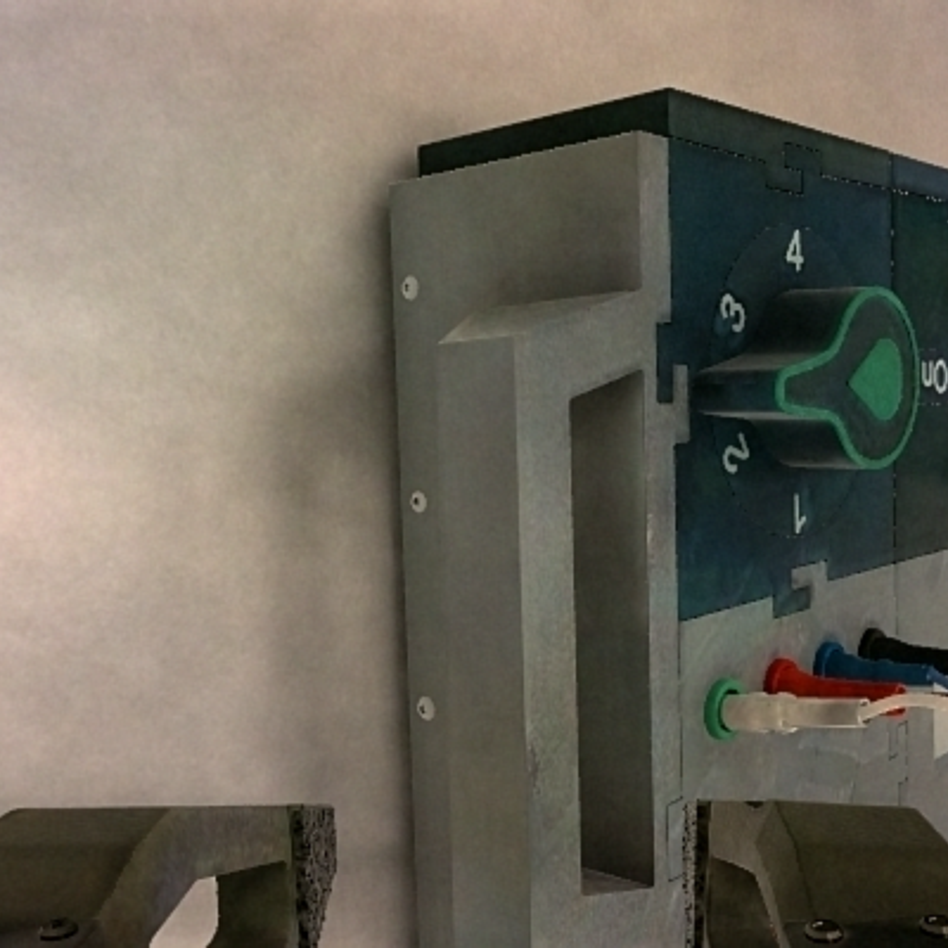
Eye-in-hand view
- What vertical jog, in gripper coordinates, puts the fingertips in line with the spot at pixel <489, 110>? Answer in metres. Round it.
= up: 0.14
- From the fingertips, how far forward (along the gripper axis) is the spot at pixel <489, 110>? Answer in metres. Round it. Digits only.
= 0.14
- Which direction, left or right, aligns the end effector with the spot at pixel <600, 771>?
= right
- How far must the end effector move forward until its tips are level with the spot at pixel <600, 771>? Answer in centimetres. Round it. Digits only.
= 6
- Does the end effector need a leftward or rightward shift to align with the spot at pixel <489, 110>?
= left
